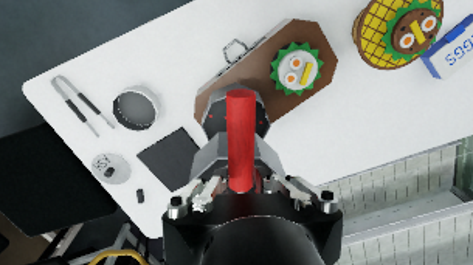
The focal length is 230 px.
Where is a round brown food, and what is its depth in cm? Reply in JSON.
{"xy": [417, 25], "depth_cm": 40.6}
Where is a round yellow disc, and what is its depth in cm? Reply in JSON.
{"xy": [374, 25], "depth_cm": 44.0}
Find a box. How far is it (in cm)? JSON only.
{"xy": [462, 42], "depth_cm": 51.4}
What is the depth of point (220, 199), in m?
0.135
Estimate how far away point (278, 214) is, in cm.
11.7
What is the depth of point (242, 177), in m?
0.214
